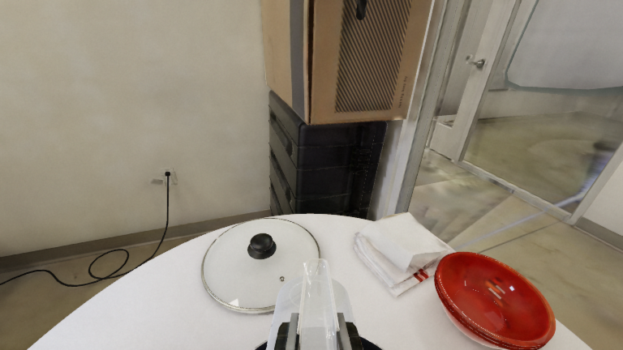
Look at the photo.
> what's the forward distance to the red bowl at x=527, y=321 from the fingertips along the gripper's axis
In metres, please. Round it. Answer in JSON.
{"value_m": 0.23}
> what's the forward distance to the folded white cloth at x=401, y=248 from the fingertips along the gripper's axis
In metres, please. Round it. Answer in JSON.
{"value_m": 0.34}
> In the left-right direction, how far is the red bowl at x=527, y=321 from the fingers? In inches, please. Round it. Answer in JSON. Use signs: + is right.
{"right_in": 13}
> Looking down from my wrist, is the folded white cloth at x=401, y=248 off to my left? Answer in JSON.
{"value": false}
